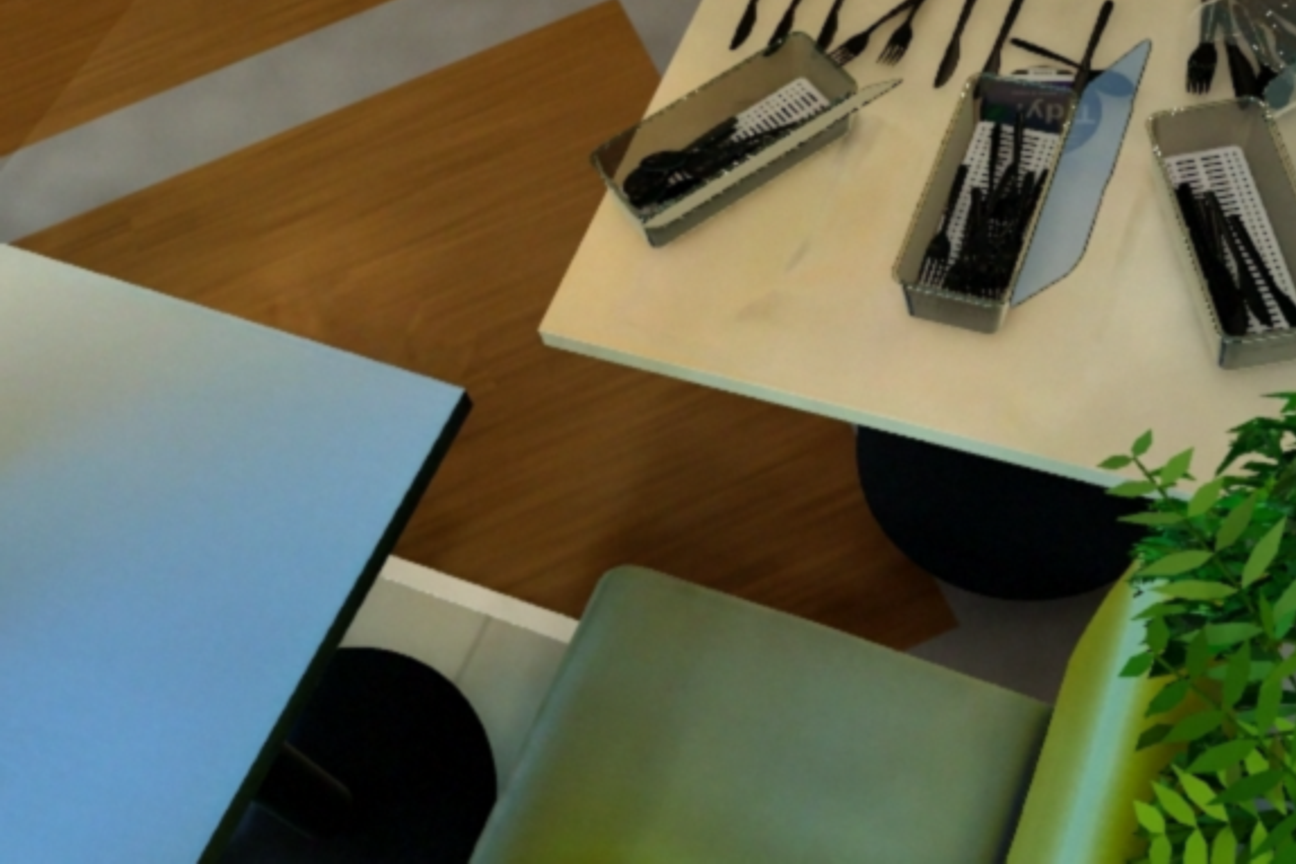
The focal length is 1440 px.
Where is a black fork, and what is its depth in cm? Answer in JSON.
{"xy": [1003, 253], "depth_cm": 134.8}
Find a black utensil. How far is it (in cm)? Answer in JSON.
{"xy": [1229, 289], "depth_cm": 129.7}
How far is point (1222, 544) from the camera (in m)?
0.64
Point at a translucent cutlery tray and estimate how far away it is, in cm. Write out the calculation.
Location: (793, 55)
Edges: (616, 205), (844, 69)
Size in pixels = √((844 − 616)² + (205 − 69)²) = 265 px
True size ≈ 27.1 cm
Depth = focal length × true size / size in pixels = 1440 × 27.1 / 265 = 147.3 cm
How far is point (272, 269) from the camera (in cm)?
247.3
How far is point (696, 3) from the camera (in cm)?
264.5
